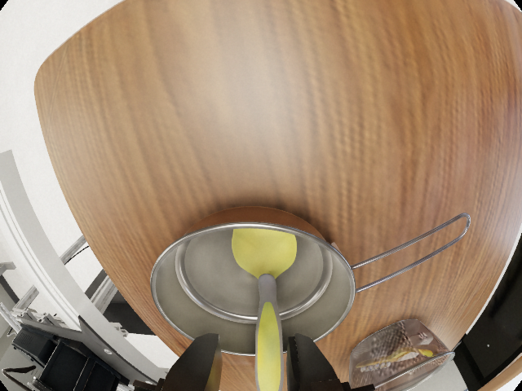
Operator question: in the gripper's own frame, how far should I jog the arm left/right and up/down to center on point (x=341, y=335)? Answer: Right by 73 mm, down by 51 mm
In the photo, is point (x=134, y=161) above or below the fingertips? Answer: Above
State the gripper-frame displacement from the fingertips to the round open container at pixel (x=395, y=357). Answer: Right by 109 mm, down by 51 mm, forward by 12 mm
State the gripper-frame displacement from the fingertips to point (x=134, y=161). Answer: Left by 60 mm, up by 94 mm, forward by 14 mm
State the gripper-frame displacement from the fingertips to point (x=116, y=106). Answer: Left by 68 mm, up by 123 mm, forward by 6 mm
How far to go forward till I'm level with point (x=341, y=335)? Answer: 51 mm
